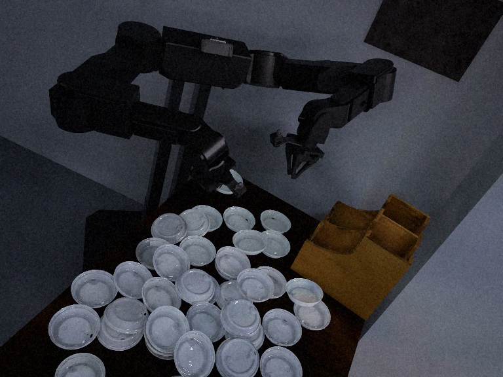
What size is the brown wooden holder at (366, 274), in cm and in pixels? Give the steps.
Actual span ≈ 31.1 cm
Edge pixels: (328, 295), (397, 197)
Span in the image = √((397 − 328)² + (295 − 197)²) = 120 px
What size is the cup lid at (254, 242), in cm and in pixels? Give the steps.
Actual span ≈ 9.0 cm
Edge pixels: (233, 242), (267, 242)
Span in the image = 267 − 233 = 34 px
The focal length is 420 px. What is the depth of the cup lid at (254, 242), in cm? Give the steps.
Depth = focal length × actual span / span in the image = 420 × 9.0 / 34 = 111.2 cm
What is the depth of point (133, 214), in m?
2.207
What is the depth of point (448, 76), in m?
1.651
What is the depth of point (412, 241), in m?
1.009
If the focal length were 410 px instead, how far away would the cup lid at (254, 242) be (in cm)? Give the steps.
Depth = focal length × actual span / span in the image = 410 × 9.0 / 34 = 108.5 cm
